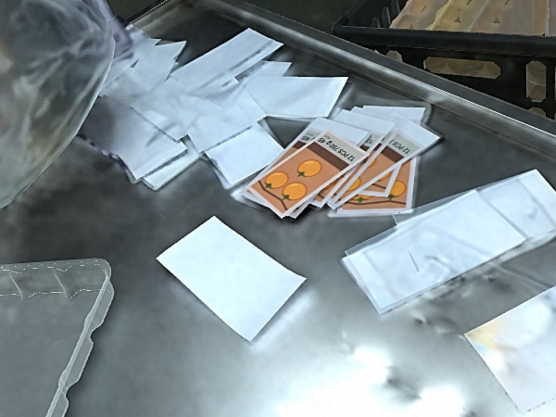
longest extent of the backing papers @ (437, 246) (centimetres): 11.8
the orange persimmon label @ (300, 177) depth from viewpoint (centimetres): 54.2
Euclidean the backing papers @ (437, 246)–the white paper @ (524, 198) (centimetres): 7.6
